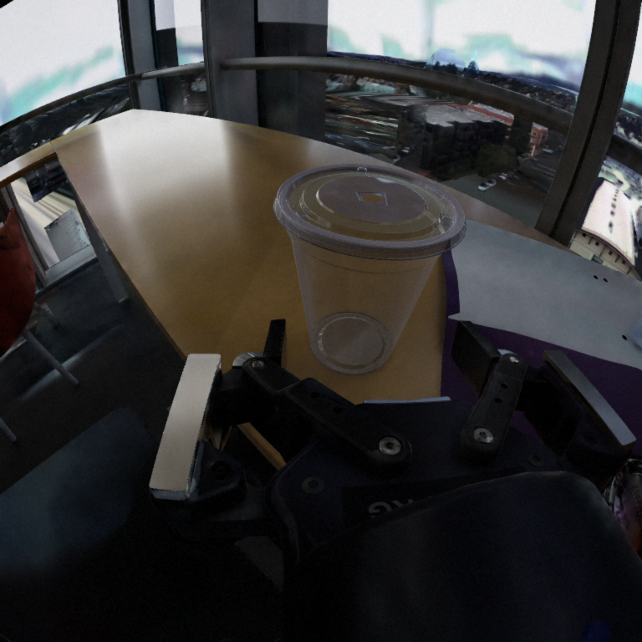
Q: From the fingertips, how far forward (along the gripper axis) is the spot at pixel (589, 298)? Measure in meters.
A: About 0.114 meters.
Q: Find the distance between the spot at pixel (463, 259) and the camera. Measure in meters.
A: About 0.322 meters.
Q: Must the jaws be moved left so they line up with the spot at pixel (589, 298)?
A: No.
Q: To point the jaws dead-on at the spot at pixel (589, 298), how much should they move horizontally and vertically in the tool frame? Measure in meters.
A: Right: 0.286 meters; down: 0.023 meters.
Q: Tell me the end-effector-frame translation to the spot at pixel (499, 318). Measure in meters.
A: Right: 0.127 meters; down: 0.029 meters; forward: 0.071 meters.
